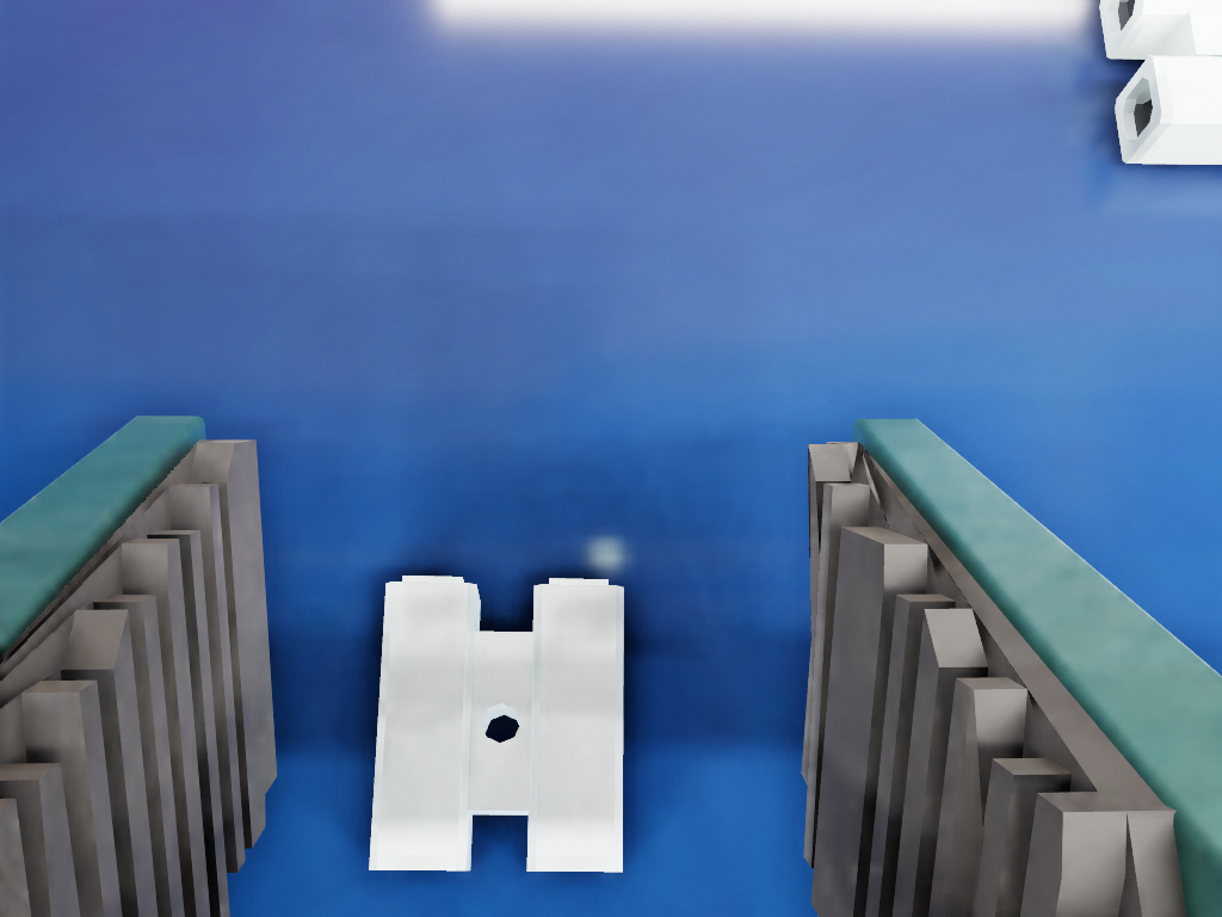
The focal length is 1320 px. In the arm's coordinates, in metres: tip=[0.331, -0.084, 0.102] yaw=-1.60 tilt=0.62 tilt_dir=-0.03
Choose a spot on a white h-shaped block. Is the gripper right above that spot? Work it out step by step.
White h-shaped block: pixel (543, 691)
Going straight down, the gripper lands at: (533, 640)
Gap right in the image ≈ 0.001 m
Gap up in the image ≈ -0.004 m
Image right, in the arm's axes = (cos(yaw), sin(yaw)) = (cos(-1.60), sin(-1.60)) = (-0.029, -1.000)
Image up, in the arm's axes = (-sin(yaw), cos(yaw)) = (1.000, -0.029)
Move = gap right × image right + gap up × image up = 0.001 × (-0.029, -1.000) + (-0.004) × (1.000, -0.029) = (-0.004, -0.001) m
New position = tip + move = (0.331, -0.084) + (-0.004, -0.001) = (0.327, -0.085) m
Length of the move = √((-0.004)² + (-0.001)²) = 0.004 m
Lined up (within 0.02 m)? 0.004 < 0.02, so yes
